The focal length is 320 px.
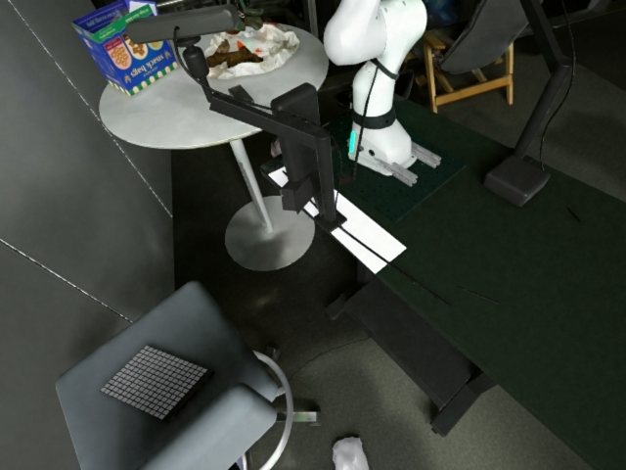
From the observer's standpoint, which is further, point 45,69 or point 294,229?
point 294,229

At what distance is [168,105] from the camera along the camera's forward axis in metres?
1.16

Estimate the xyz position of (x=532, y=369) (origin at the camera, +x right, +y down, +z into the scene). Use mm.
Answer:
(423, 259, 613)

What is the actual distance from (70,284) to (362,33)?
47.03 inches

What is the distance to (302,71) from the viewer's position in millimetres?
1191

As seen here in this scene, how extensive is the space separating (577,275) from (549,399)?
0.29 metres

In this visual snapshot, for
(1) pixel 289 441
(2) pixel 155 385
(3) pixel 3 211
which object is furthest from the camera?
(1) pixel 289 441

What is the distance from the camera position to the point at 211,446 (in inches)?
18.69

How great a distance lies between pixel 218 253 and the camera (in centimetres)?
209.1

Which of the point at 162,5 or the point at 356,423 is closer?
the point at 356,423

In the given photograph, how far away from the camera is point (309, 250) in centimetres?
202.3

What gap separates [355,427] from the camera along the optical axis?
144.1 centimetres

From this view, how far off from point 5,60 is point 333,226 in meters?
1.30

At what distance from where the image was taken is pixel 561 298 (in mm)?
687

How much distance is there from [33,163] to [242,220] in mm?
1222

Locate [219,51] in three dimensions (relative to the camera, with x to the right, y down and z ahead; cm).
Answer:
(-35.2, -69.1, 120.0)

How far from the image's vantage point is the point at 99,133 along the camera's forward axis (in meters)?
1.61
